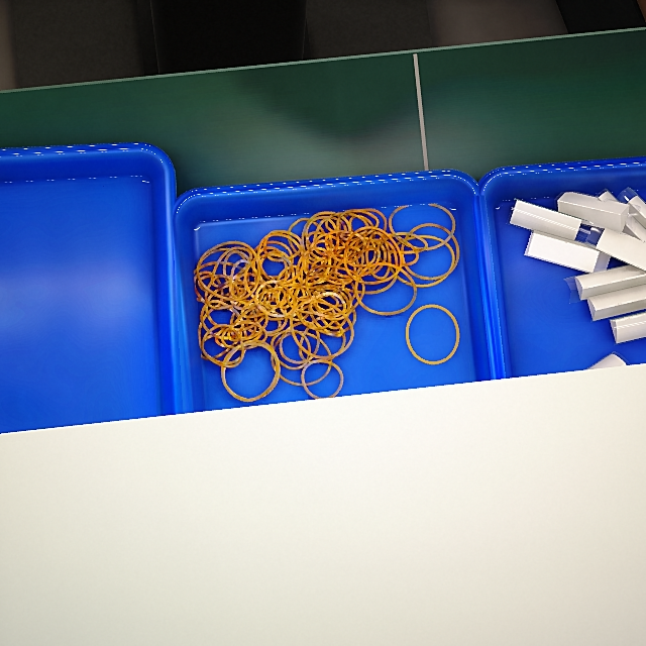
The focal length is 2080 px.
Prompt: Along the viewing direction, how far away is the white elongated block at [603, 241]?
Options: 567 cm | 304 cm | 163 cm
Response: 163 cm

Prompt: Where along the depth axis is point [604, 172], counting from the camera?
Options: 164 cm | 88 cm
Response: 164 cm

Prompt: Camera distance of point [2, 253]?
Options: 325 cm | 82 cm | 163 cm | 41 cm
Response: 163 cm

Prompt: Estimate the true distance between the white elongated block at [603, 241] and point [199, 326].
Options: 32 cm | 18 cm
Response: 32 cm

